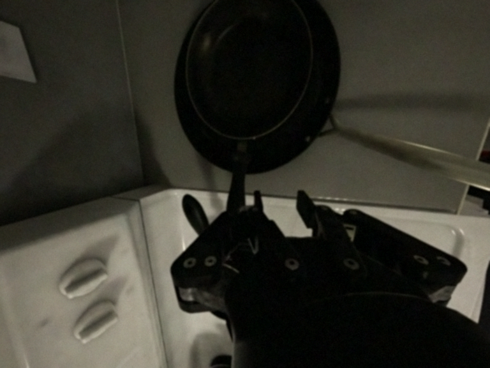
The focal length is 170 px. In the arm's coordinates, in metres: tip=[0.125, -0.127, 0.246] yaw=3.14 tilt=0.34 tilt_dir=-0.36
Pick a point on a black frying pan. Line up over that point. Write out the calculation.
Black frying pan: at (263, 75)
Going straight down, the gripper lands at: (289, 173)
Error right in the picture ≈ -0.047 m
Error up in the picture ≈ 0.162 m
Picture right, in the arm's axes = (cos(yaw), sin(yaw)) = (cos(3.14), sin(3.14)) = (-1.000, 0.002)
Picture up, in the arm's axes = (-sin(yaw), cos(yaw)) = (-0.002, -1.000)
Move = error right · picture right + error up · picture up = -0.047 · (-1.000, 0.002) + 0.162 · (-0.002, -1.000) = (0.047, -0.162) m
Target = tip + move = (0.125, -0.127) + (0.047, -0.162) = (0.172, -0.289) m
Distance to move = √(0.047² + (-0.162)²) = 0.169 m
Lined up before the move (within 0.02 m)? 0.169 ≥ 0.02, so no
